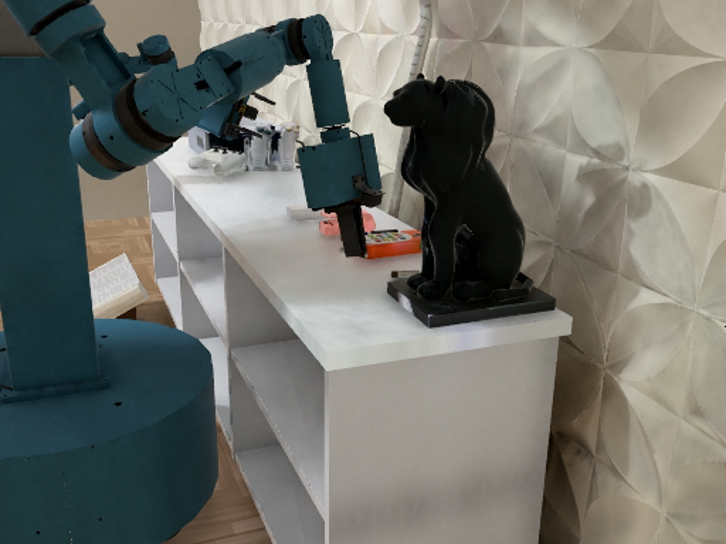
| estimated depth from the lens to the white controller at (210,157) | 191.0cm |
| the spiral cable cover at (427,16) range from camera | 138.7cm |
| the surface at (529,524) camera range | 109.3cm |
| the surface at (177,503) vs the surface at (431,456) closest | The surface at (431,456) |
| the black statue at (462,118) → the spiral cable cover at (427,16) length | 55.6cm |
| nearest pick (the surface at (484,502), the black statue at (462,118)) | The black statue at (462,118) |
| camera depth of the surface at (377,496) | 97.3cm |
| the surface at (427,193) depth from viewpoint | 95.9cm |
